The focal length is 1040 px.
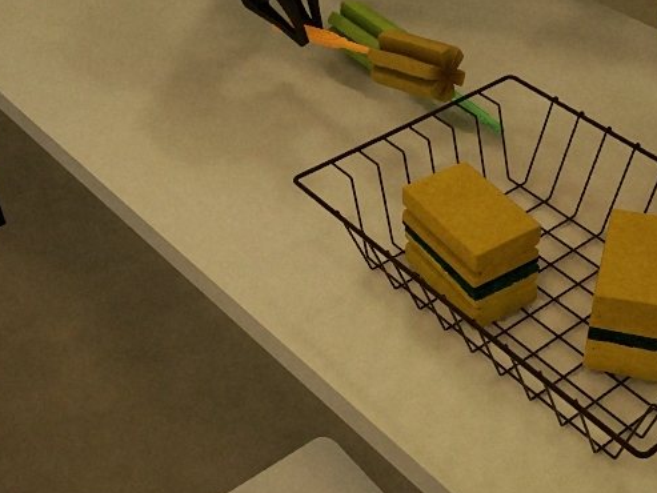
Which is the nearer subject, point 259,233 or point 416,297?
point 416,297

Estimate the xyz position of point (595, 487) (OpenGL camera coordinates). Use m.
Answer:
(0.184, -0.166, -0.714)

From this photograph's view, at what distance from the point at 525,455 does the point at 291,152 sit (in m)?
0.42

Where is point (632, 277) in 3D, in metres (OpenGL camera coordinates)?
(0.221, -0.023, -0.748)

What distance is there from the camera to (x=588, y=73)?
110.2cm

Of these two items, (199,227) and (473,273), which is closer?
(473,273)

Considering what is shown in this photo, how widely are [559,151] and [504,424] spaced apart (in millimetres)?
344

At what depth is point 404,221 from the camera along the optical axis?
865mm

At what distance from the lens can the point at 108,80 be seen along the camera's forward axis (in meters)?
1.15

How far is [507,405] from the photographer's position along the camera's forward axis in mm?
773

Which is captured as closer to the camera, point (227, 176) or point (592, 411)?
point (592, 411)

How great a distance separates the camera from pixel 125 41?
1.21 meters

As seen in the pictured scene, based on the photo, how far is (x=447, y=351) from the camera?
81.8 centimetres

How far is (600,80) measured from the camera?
109.2 centimetres

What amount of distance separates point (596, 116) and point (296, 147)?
1.001ft

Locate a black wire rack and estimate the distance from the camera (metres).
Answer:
(499, 345), 0.702 metres

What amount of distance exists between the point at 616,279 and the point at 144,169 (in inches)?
19.08

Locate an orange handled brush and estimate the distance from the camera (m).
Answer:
(413,76), 0.965 m

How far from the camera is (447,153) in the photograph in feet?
3.32
